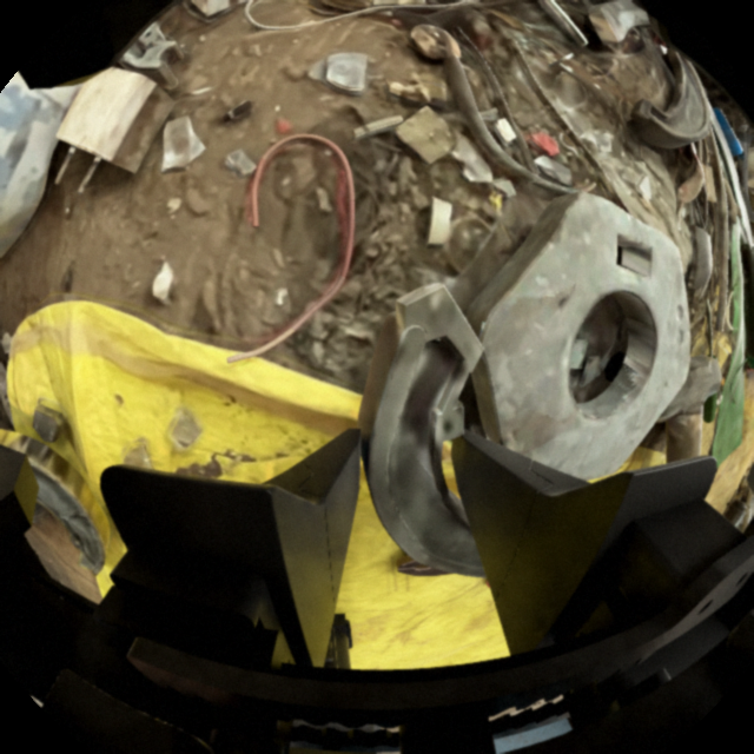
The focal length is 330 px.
Operator: To center the flat beige flake at pixel (x=423, y=136) on the gripper's axis, what sideways and vertical motion is required (cm)?
Robot: 1.7 cm right / 13.6 cm up
Operator: Measure the gap from the fingertips to the pinkish red wire at pixel (x=306, y=136). Answer in cm.
Robot: Around 15.3 cm
Operator: In which direction and by how much should the end effector translate sideways to align with the grey plate at pixel (x=528, y=385) (cm)?
Robot: 6.4 cm right
Operator: In the direction the fingers point, how far is the grey plate at pixel (x=528, y=385) ahead of the jaws (cm)?
Robot: Around 3.8 cm
